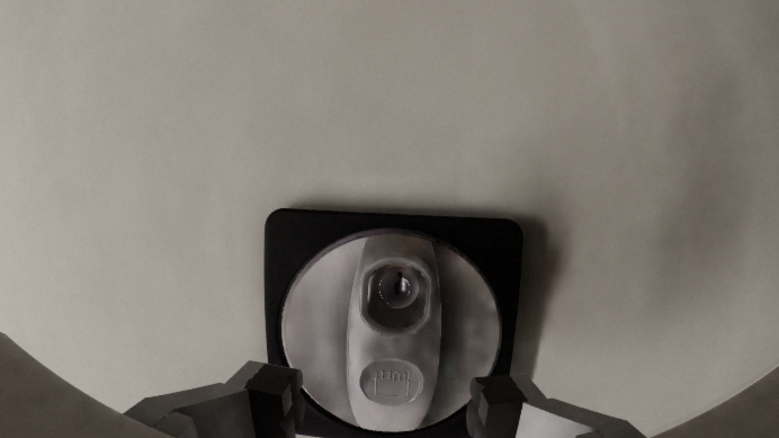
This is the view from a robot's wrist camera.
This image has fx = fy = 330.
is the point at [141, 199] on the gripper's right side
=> No
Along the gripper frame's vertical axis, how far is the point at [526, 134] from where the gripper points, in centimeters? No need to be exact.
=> 8cm up
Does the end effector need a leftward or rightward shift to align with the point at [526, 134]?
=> Right
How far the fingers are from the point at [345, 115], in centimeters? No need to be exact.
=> Roughly 9cm
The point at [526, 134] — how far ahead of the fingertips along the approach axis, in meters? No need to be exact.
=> Roughly 0.03m
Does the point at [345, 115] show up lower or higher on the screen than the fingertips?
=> Higher
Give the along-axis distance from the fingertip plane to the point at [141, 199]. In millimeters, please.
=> Roughly 25mm
